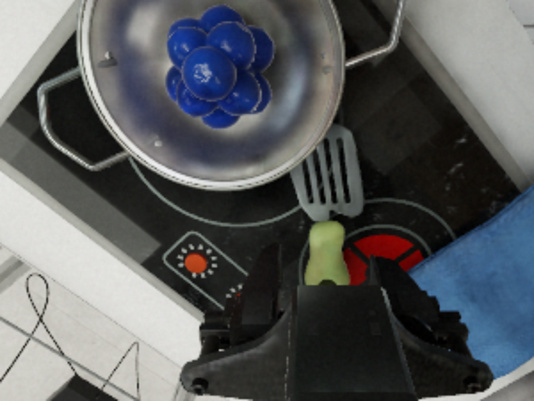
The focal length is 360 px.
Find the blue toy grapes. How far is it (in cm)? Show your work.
Pixel: (223, 95)
Endpoints: (217, 129), (222, 5)
Size in pixels = √((222 - 217)² + (129 - 5)²) = 124 px
Physical size ≈ 4.8 cm
Distance from the camera = focal length × physical size / size in pixels = 360 × 4.8 / 124 = 13.9 cm
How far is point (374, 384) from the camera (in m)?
0.078
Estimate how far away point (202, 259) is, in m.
0.199
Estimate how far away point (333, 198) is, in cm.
18.8
